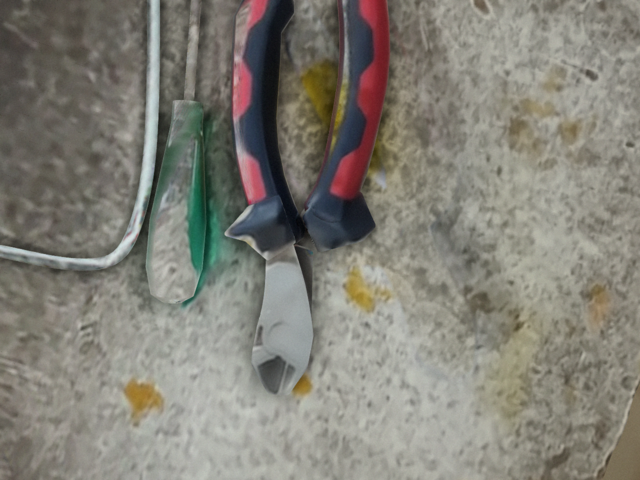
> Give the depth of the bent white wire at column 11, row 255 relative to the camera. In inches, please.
11.5 in
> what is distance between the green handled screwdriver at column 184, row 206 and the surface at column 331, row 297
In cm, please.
7.6 cm
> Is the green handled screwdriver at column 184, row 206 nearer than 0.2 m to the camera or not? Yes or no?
No
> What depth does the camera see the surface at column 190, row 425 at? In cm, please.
30.6 cm
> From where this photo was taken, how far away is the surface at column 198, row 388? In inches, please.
12.0 in
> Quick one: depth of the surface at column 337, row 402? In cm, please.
30.4 cm
